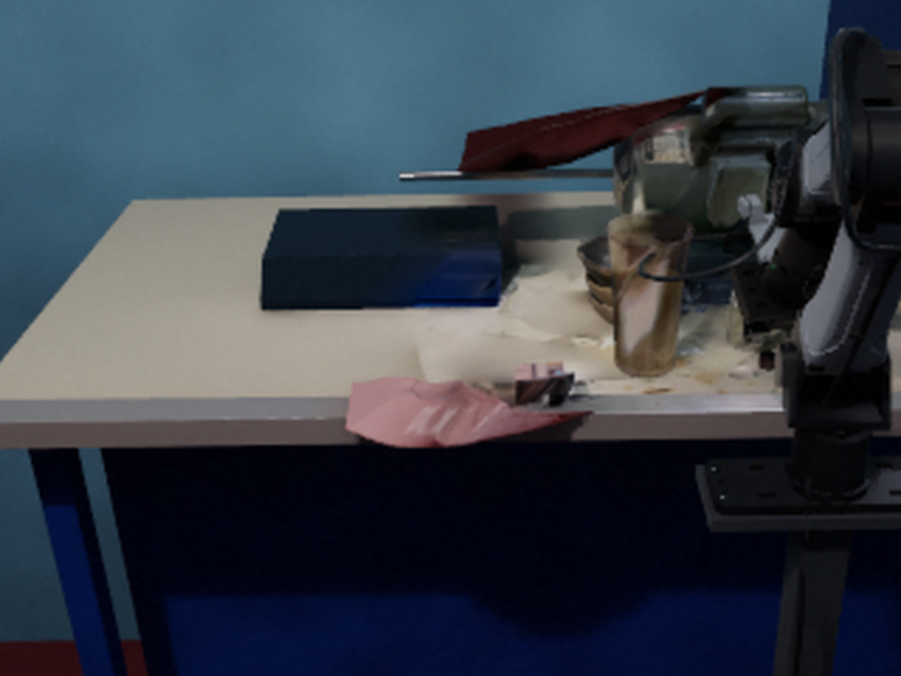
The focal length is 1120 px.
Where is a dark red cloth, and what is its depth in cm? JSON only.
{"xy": [525, 147], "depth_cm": 132.9}
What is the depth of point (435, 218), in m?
1.421
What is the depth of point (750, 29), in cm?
160.9
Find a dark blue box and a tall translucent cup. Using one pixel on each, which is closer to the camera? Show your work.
Dark blue box: pixel (404, 243), depth: about 135.1 cm
Tall translucent cup: pixel (649, 305), depth: about 112.8 cm
Depths: 112.8 < 135.1
Closer to the camera: tall translucent cup
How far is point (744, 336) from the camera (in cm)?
118.0
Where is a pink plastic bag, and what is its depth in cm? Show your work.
Location: (381, 415)
Edges: (349, 412), (593, 412)
Size in pixels = 593 - 349 = 244 px
Real size: about 24.2 cm
Depth = focal length * real size / size in pixels = 1120 * 24.2 / 244 = 111.1 cm
